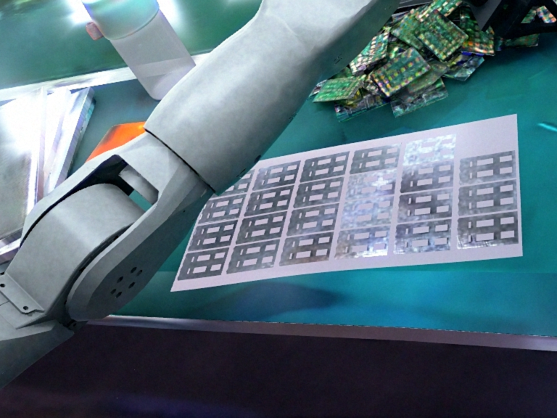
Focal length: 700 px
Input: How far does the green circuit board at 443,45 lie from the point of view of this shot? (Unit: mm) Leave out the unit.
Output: 809
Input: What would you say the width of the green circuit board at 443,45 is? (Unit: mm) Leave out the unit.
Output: 40
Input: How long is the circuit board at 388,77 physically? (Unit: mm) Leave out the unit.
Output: 64
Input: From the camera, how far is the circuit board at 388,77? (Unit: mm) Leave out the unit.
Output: 823
